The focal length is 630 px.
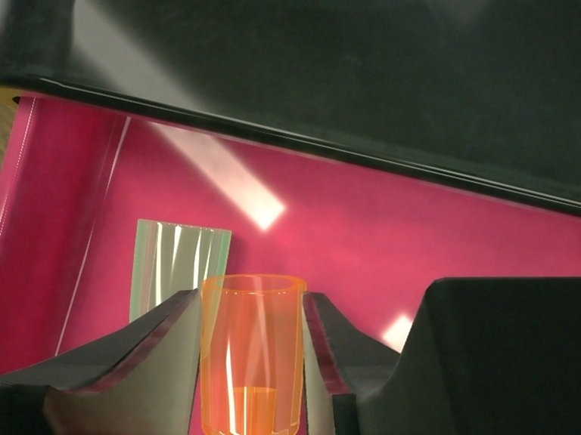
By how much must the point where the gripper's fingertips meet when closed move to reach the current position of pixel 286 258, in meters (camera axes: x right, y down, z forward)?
(0.007, -0.003, 0.034)

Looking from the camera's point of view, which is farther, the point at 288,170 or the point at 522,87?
the point at 288,170

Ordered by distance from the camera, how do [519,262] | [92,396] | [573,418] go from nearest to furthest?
1. [573,418]
2. [92,396]
3. [519,262]

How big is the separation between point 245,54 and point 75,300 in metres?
0.092

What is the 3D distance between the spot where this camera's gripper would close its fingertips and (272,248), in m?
0.035

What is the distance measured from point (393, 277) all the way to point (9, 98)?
0.349 feet

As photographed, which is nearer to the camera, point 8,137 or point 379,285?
point 379,285

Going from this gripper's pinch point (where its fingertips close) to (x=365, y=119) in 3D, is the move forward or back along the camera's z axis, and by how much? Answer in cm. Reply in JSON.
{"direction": "back", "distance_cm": 1.8}

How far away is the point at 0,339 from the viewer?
0.508 ft

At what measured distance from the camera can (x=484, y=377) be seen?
29mm

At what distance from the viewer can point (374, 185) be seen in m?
0.174

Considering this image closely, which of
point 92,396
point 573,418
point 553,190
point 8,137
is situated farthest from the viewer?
point 8,137

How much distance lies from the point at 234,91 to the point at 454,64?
43mm

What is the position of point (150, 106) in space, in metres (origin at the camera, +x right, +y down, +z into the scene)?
(-0.027, -0.022, 0.125)

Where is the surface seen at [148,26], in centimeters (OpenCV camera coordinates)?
(-2.8, -3.8, 12.6)

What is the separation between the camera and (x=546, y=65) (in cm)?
12.0

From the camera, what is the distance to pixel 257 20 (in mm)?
124

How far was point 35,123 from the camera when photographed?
0.490 ft

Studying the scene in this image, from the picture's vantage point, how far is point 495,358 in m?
0.029

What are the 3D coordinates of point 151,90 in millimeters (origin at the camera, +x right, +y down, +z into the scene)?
(-27, -25, 125)

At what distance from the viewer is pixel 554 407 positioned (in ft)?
0.090

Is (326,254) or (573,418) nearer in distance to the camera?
(573,418)

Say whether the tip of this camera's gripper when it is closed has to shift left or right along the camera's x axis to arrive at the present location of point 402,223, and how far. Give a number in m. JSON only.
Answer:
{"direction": "right", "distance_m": 0.039}

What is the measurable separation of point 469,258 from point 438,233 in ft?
0.035

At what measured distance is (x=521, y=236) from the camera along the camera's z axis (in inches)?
6.71

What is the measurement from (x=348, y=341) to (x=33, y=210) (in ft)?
0.314

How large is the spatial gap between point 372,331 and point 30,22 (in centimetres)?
11.2
